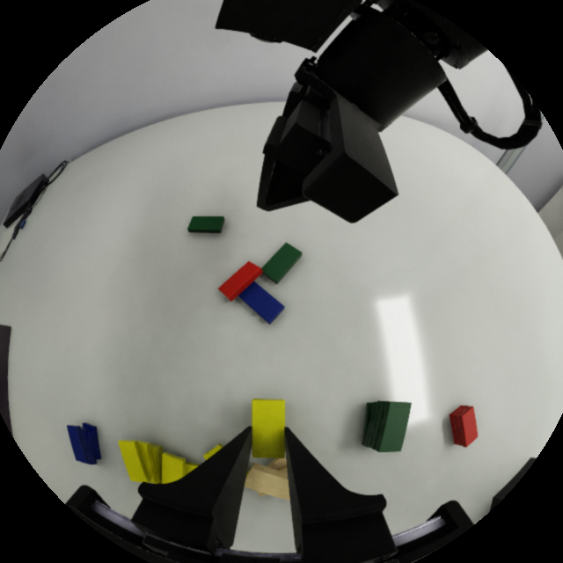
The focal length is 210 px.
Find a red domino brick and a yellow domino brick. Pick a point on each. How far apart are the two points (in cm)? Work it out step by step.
Red domino brick: pixel (230, 287), depth: about 19.6 cm
Yellow domino brick: pixel (273, 440), depth: about 11.0 cm
Offset across the image: about 10.4 cm
Depth offset = 19.6 - 11.0 = 8.6 cm
Distance = sqrt(offset across the image^2 + depth offset^2) = sqrt(10.4^2 + 8.6^2) = 13.5 cm
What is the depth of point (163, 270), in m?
0.217
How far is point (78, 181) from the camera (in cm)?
32.3
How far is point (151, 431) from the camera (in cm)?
14.4
